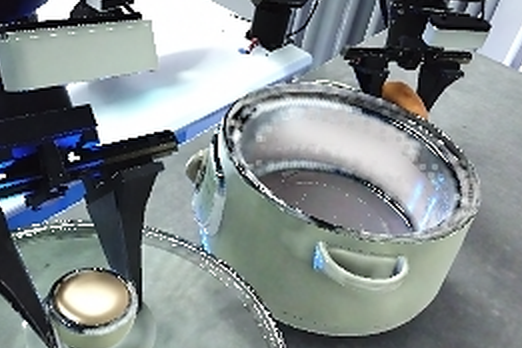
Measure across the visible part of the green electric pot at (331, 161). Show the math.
Real size ≈ 22.9 cm
Edges: (209, 148), (449, 268)
Size in the image = √((449 − 209)² + (268 − 148)²) = 268 px
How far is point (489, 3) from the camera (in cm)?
171.1
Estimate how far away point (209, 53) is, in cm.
90.5
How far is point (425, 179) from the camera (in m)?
0.590
